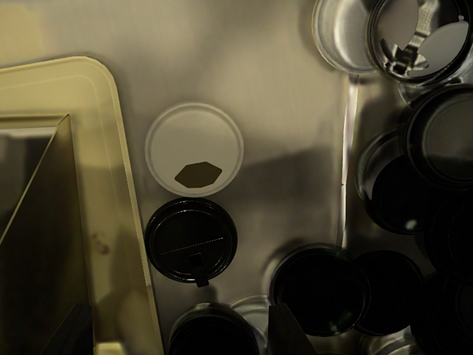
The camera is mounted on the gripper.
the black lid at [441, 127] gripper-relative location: Right by 209mm, up by 69mm, forward by 212mm
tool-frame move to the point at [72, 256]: Left by 95mm, down by 40mm, forward by 217mm
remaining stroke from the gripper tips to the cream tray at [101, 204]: 257mm
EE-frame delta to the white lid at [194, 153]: Right by 10mm, up by 44mm, forward by 249mm
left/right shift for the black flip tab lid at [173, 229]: Left by 9mm
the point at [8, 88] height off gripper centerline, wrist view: Up by 101mm
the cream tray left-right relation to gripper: Left
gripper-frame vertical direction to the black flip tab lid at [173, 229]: Down
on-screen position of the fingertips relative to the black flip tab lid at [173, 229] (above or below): Below
